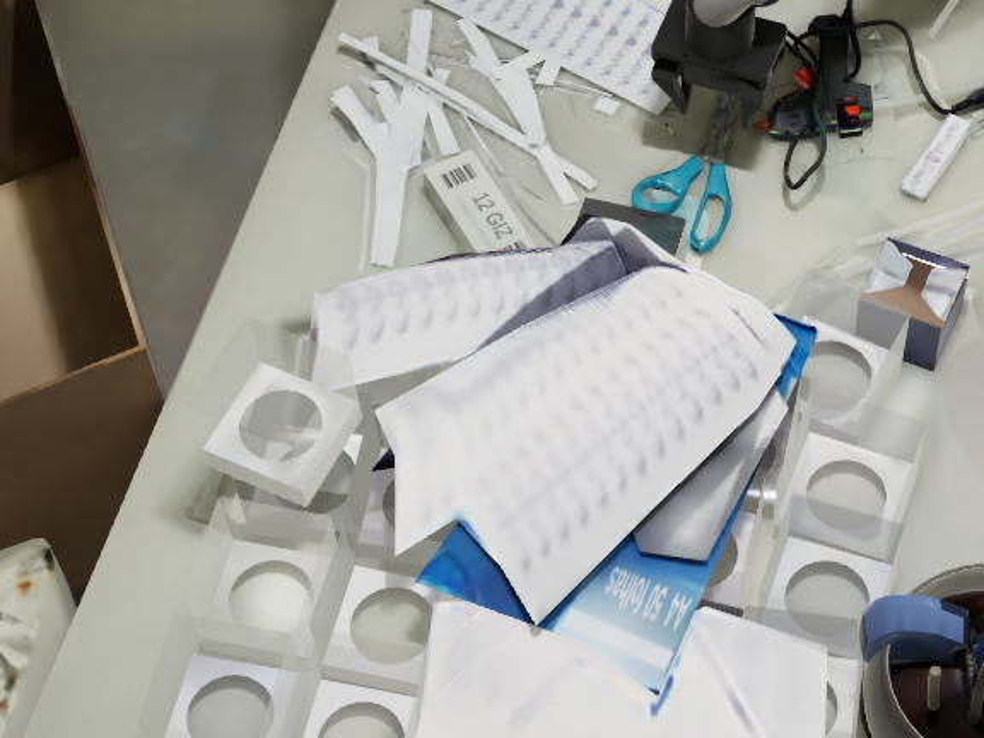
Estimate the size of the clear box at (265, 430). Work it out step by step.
True size ≈ 12.5 cm
Edges: (244, 481), (305, 338)
Size in pixels = √((305 − 244)² + (481 − 338)²) = 155 px
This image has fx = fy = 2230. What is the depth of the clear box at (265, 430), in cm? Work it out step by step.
Depth = focal length × true size ÷ size in pixels = 2230 × 12.5 ÷ 155 = 179.8 cm
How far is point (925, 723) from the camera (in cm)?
158.7
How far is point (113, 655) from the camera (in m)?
1.762
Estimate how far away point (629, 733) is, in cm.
161.7
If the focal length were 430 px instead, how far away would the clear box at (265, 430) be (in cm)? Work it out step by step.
Depth = focal length × true size ÷ size in pixels = 430 × 12.5 ÷ 155 = 34.7 cm
